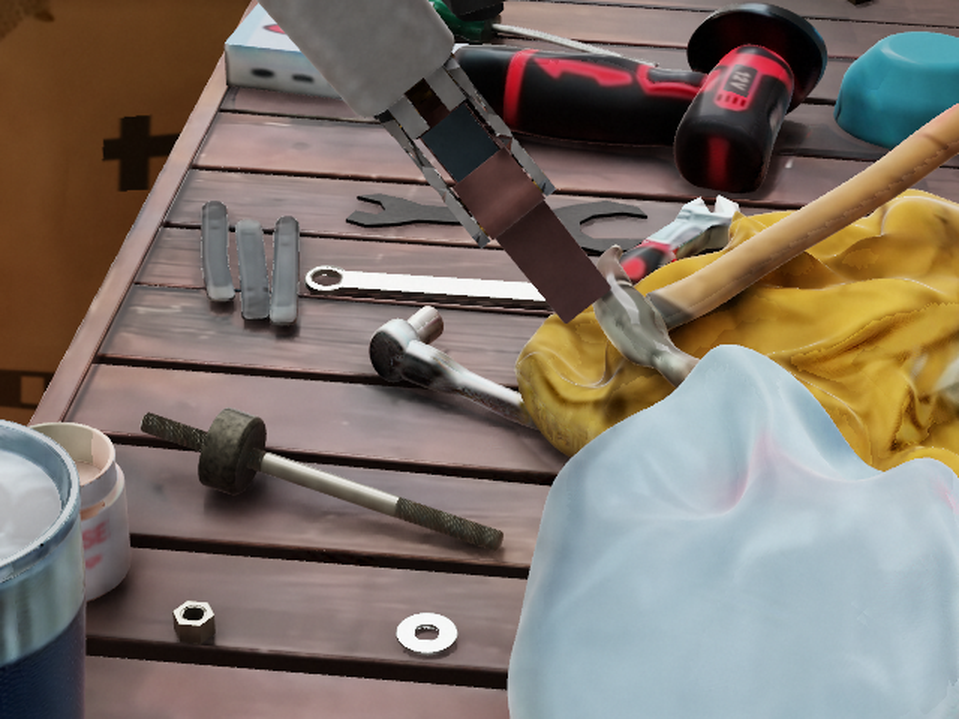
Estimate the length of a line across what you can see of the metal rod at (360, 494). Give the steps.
Physical size ≈ 17.2 cm
Opposite edges: (140, 421), (501, 541)
Size in pixels = √((501 − 140)² + (541 − 421)²) = 380 px
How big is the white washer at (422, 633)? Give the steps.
Physical size ≈ 2.4 cm
Opposite edges: (397, 633), (457, 633)
Size in pixels = 457 − 397 = 60 px
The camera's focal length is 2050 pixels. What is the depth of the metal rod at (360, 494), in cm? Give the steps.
Depth = focal length × physical size / size in pixels = 2050 × 17.2 / 380 = 92.8 cm
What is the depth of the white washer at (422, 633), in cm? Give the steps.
Depth = focal length × physical size / size in pixels = 2050 × 2.4 / 60 = 82.0 cm
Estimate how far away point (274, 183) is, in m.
1.175
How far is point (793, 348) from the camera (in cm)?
92.8
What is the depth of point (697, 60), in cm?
123.6
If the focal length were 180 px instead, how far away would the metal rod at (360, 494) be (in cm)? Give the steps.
Depth = focal length × physical size / size in pixels = 180 × 17.2 / 380 = 8.1 cm
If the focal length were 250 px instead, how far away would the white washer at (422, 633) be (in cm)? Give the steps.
Depth = focal length × physical size / size in pixels = 250 × 2.4 / 60 = 10.0 cm
